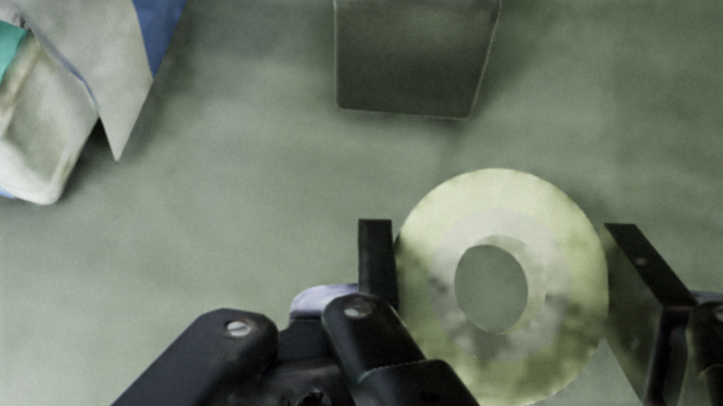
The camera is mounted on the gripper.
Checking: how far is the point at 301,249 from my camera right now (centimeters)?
Approx. 22.5 centimeters
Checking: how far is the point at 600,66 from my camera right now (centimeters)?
Approx. 24.4 centimeters
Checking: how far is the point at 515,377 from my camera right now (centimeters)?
Approx. 15.7 centimeters
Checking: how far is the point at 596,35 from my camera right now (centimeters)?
Approx. 24.8 centimeters
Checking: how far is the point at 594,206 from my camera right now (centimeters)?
Approx. 23.0 centimeters
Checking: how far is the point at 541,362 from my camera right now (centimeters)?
Approx. 15.8 centimeters
